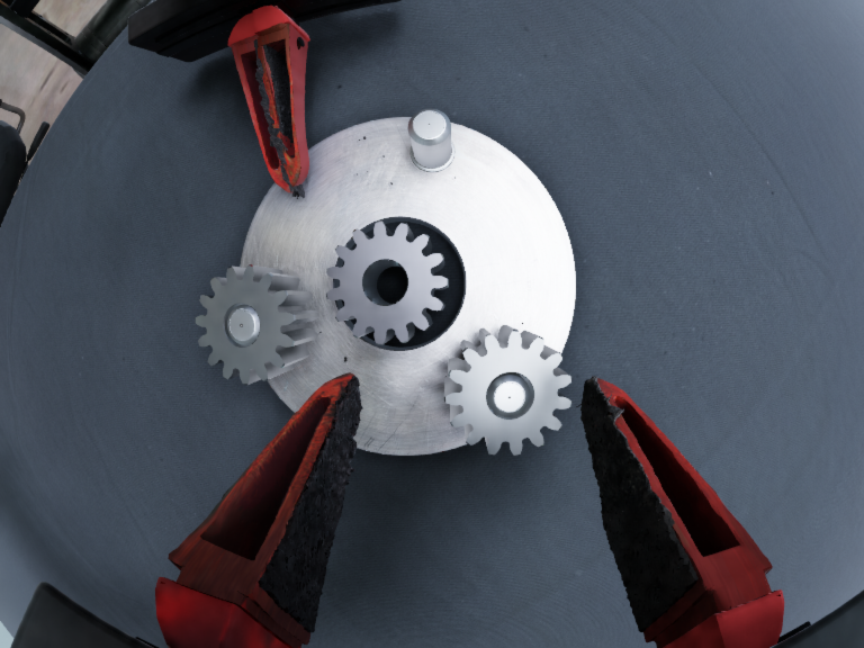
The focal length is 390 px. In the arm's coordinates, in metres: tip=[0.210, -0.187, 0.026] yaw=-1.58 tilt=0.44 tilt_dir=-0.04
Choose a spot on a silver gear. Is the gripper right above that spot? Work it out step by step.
Silver gear: at (467, 390)
Where the gripper would land: (467, 383)
Offset right in the picture ~ -0.001 m
Offset up in the picture ~ -0.002 m
Picture right, in the arm's axes = (cos(yaw), sin(yaw)) = (cos(-1.58), sin(-1.58)) = (-0.009, -1.000)
Picture up, in the arm's axes = (-sin(yaw), cos(yaw)) = (1.000, -0.009)
Move = offset right * picture right + offset up * picture up = -0.001 * (-0.009, -1.000) + (-0.002) * (1.000, -0.009) = (-0.002, 0.001) m
Goal = tip + move = (0.210, -0.187) + (-0.002, 0.001) = (0.208, -0.186) m
Length of the move = sqrt((-0.002)**2 + 0.001**2) = 0.002 m
Lined up (within 0.02 m)? 0.002 < 0.02, so yes
